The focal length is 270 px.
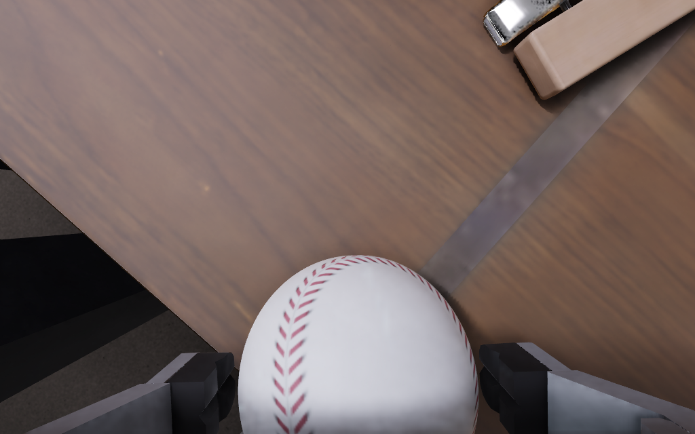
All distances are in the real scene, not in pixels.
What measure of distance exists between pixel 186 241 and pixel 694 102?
0.25 metres

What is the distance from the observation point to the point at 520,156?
12.5 cm

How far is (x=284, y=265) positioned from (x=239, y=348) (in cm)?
4.5

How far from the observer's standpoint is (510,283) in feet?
0.41

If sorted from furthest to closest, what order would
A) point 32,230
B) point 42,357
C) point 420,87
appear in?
point 32,230, point 42,357, point 420,87

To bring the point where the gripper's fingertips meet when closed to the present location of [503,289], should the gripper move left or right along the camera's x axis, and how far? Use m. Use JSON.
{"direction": "right", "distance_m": 0.071}

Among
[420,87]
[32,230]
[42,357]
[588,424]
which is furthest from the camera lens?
[32,230]

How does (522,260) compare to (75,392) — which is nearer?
(522,260)

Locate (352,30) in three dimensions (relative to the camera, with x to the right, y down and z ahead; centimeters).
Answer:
(0.2, -8.6, 12.4)

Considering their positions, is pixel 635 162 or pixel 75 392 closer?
pixel 635 162

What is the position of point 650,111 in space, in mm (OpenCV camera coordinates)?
(142, -49, 125)

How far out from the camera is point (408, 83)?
4.89 inches

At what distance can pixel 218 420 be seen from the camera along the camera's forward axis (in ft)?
0.24

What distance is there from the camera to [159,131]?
0.12 m

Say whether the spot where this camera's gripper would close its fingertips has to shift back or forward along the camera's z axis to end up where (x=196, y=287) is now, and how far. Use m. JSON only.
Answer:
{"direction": "forward", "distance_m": 0.039}

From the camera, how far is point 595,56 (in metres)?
0.11

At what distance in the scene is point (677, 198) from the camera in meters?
0.13

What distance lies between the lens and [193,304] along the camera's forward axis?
0.410 feet

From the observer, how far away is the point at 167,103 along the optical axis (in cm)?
12.3

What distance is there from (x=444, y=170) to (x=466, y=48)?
0.188 feet

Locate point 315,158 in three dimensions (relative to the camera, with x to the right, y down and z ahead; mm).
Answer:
(-15, -27, 124)

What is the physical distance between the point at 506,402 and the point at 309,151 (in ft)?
0.37

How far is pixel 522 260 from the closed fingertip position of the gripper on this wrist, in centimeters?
9.3

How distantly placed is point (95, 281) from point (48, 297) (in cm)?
6.3

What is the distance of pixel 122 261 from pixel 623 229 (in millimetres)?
235

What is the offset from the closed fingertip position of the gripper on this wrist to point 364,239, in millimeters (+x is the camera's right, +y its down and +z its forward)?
(5, -38, 40)
